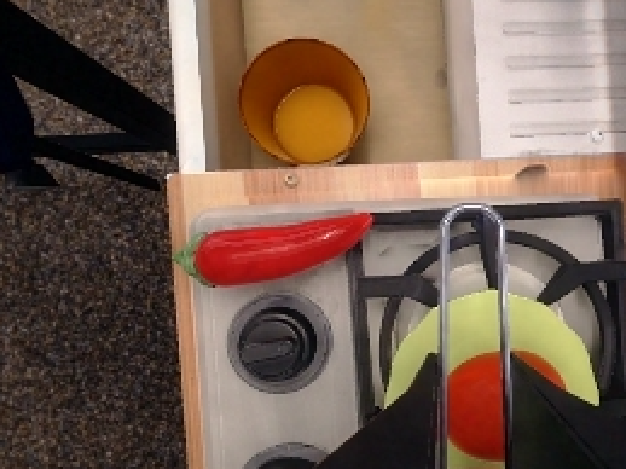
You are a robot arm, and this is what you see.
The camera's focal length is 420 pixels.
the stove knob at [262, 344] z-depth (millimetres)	193
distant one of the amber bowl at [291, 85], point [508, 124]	amber bowl at [291, 85]
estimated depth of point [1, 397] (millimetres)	844
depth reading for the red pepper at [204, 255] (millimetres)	198
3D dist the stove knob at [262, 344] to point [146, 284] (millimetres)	666
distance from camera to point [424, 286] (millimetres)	183
